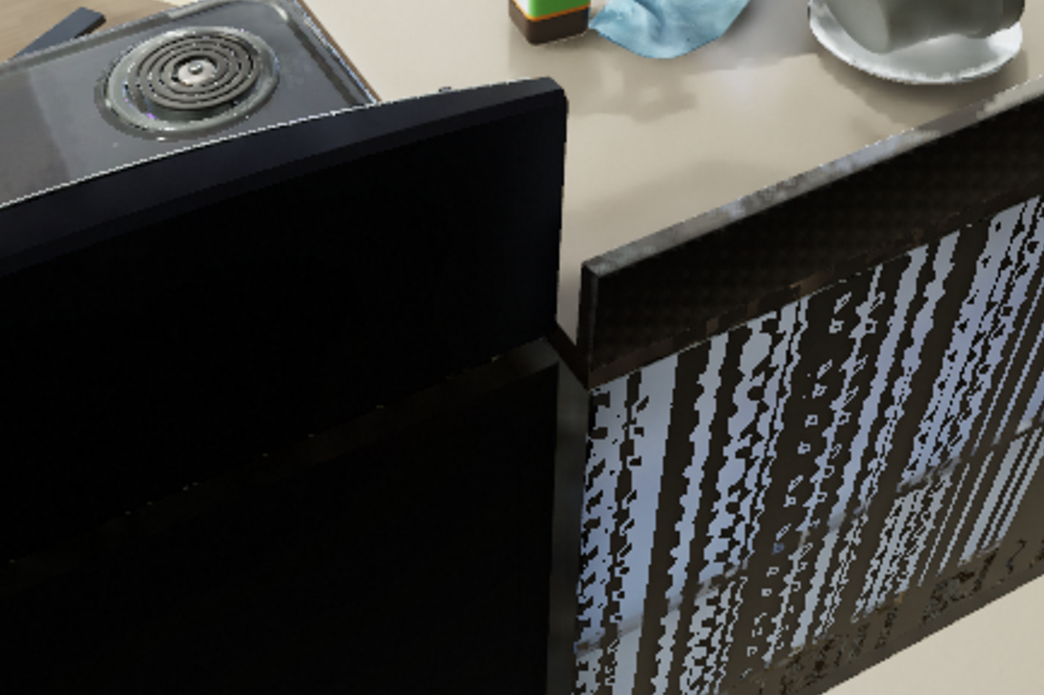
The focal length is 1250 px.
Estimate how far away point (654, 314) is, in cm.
100.0
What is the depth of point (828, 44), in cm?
124.6
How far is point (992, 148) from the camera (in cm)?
106.5
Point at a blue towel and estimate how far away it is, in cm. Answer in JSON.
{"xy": [630, 20], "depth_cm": 135.0}
